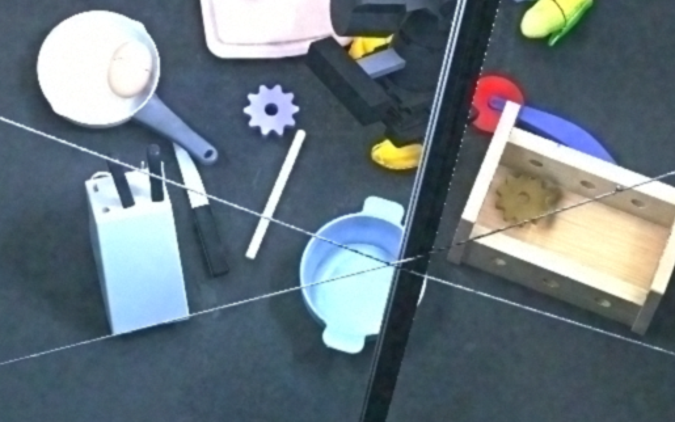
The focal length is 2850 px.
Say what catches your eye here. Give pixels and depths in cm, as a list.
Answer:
- purple toy gear [285,101]: 277.1 cm
- white frying pan [75,64]: 277.8 cm

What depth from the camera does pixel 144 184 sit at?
262.0cm

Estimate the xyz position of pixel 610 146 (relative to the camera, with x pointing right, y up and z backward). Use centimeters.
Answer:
(26.6, 6.3, -278.6)

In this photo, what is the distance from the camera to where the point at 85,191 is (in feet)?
8.983

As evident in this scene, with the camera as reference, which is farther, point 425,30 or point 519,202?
point 519,202

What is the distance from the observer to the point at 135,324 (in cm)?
266.5

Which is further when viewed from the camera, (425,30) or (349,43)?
(349,43)

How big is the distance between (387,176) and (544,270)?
19.6cm

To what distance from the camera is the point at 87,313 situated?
269.7cm

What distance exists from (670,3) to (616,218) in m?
0.241

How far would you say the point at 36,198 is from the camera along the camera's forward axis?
107.60 inches

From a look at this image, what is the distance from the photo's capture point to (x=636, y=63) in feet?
9.243

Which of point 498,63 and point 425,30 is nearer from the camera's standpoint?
point 425,30

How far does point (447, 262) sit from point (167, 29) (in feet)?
1.185

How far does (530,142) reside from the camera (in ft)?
8.865

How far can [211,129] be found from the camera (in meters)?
2.768

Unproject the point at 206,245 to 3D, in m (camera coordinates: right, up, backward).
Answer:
(-0.125, -0.033, -2.714)

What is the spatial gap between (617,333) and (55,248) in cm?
54.2
